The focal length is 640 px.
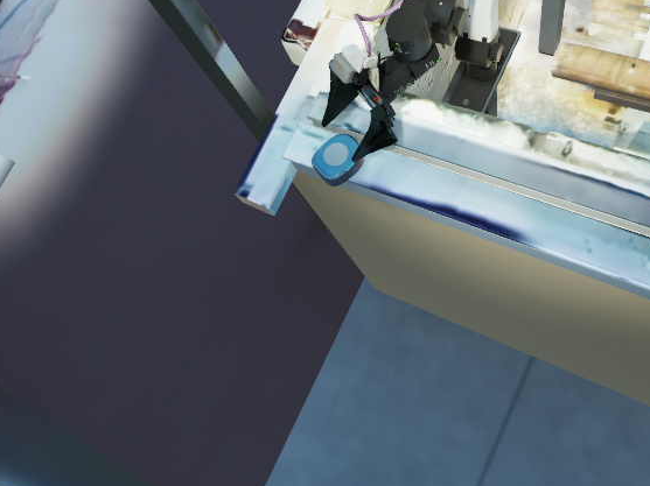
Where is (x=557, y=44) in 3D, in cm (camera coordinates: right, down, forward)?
(73.3, -62.7, 203.2)

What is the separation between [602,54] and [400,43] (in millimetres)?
657

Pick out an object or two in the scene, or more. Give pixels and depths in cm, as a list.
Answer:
- brown pipe (635, 84): 132.5 cm
- small rounded container (333, 170): 106.9 cm

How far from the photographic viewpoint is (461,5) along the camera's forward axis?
1004 mm

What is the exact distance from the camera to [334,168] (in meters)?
1.070

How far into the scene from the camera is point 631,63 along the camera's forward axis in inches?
52.24

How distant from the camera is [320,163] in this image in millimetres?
1080

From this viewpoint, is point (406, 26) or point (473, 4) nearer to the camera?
point (406, 26)

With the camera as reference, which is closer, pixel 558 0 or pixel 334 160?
pixel 334 160

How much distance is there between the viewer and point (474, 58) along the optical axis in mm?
1285

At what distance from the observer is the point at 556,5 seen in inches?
72.26

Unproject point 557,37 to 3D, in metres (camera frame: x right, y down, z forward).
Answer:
(0.716, -0.634, 1.985)

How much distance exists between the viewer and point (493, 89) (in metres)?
1.388

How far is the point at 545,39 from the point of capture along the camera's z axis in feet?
6.552

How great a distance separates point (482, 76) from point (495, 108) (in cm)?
21.9

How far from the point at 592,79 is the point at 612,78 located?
39mm

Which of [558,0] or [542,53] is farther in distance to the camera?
[542,53]

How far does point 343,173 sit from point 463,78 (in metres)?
0.495
